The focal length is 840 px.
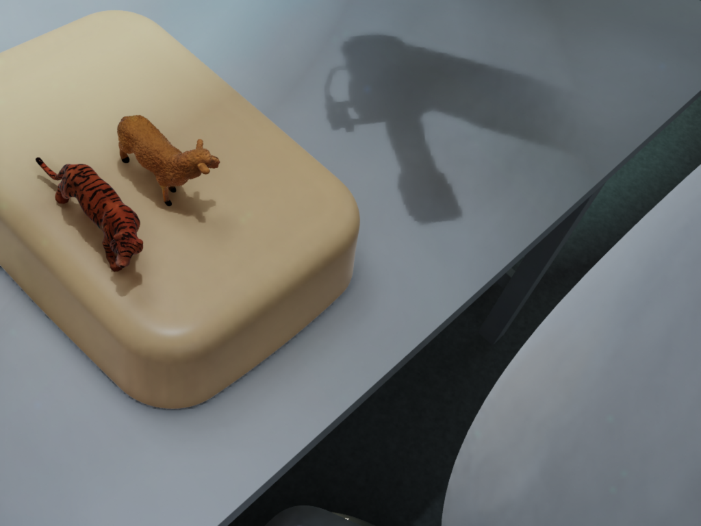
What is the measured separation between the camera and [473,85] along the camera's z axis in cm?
92.7

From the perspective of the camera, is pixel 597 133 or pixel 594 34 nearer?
pixel 597 133

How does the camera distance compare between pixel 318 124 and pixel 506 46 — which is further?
pixel 506 46

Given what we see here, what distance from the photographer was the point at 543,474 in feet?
0.77

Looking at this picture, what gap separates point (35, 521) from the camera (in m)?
0.57

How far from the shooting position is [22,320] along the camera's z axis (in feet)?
2.17

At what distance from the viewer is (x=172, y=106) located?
28.00 inches

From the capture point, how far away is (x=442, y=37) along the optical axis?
0.97m

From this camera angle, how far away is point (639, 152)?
2.08 metres

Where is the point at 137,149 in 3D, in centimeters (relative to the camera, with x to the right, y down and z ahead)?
(-15.8, -8.4, 62.0)

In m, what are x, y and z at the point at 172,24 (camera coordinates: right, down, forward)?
(-0.190, -0.254, 0.890)

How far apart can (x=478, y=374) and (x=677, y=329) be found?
143.1 centimetres

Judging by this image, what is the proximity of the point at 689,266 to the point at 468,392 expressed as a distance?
4.569ft

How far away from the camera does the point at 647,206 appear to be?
197.5cm

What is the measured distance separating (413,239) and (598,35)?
43.1cm

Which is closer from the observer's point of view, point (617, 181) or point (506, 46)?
point (506, 46)

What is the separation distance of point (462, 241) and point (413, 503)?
78.0cm
